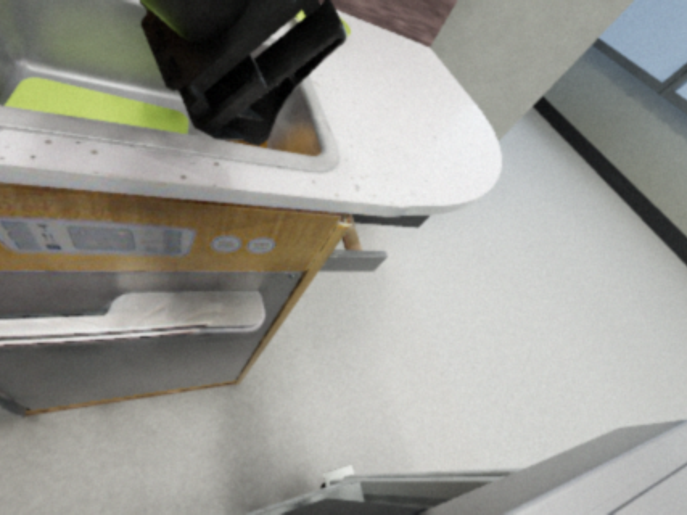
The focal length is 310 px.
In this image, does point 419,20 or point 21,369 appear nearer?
point 21,369

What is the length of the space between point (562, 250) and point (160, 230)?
1757 mm

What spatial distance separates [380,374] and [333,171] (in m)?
0.64

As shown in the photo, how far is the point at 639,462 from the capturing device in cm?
15.7

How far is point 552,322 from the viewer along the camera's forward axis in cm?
116.7

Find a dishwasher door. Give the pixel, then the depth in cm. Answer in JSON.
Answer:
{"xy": [145, 332], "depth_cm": 22.4}

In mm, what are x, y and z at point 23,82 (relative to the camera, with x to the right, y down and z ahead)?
(-243, -132, 213)

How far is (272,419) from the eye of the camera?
0.59 meters

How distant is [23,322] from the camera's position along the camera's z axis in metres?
0.19

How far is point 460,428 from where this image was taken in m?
0.76

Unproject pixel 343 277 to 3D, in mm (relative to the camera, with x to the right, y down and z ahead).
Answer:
(-5, 56, 862)

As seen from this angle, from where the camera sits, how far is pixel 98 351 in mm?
309

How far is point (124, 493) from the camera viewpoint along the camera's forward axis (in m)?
0.44

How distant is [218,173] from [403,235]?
3.127ft

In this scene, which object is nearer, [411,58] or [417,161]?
[417,161]

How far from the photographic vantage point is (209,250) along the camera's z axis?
0.21m

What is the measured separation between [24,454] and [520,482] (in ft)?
2.08

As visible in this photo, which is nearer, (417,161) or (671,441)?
(671,441)
